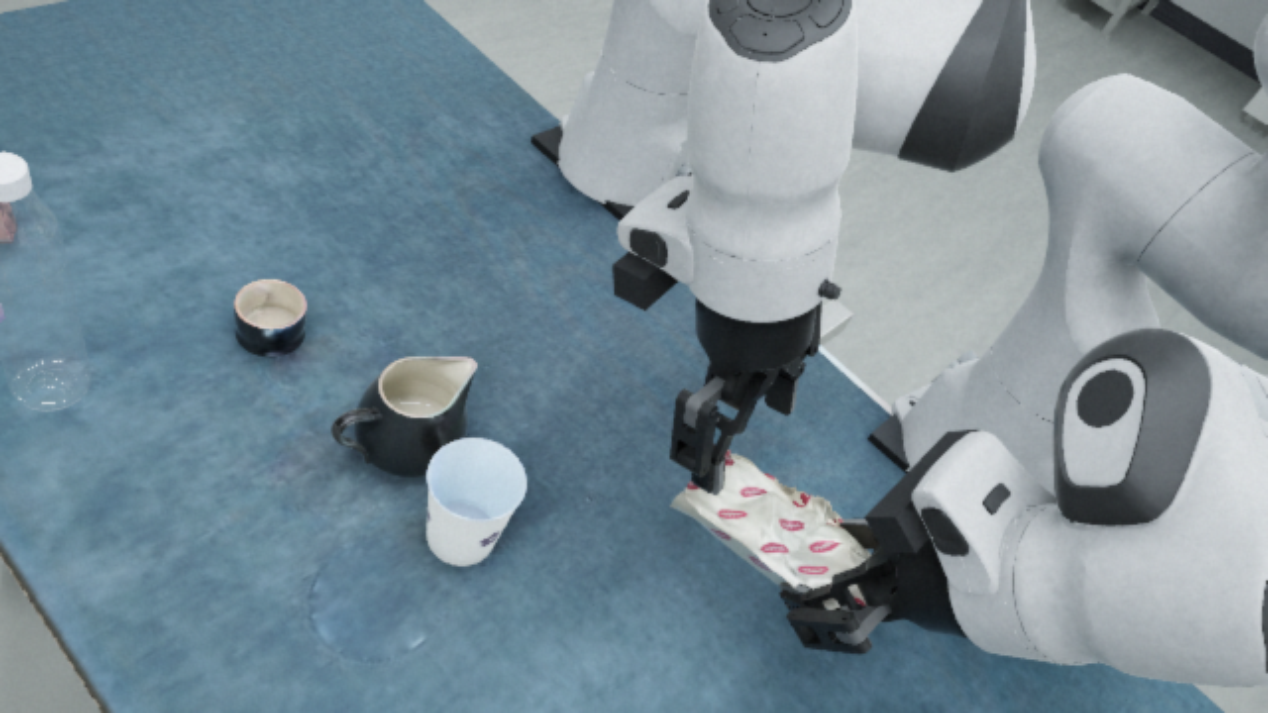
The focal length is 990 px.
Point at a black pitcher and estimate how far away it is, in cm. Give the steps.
Location: (389, 418)
Edges: (364, 463), (469, 358)
Span in the image = sqrt((469 - 364)**2 + (463 - 358)**2) = 148 px
Real span ~ 11.5 cm
Distance = focal length * real span / span in the image = 990 * 11.5 / 148 = 76.9 cm
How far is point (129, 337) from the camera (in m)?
0.813
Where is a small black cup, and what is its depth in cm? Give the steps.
Location: (262, 309)
Edges: (270, 279), (270, 356)
Span in the image = 356 - 279 = 77 px
Real span ~ 6.6 cm
Distance = focal length * real span / span in the image = 990 * 6.6 / 77 = 84.9 cm
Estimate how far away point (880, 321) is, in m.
2.272
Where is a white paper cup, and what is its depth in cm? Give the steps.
Location: (466, 525)
Edges: (476, 438), (476, 561)
Span in the image = 561 - 438 = 123 px
Real span ~ 9.5 cm
Distance = focal length * real span / span in the image = 990 * 9.5 / 123 = 76.5 cm
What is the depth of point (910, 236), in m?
2.528
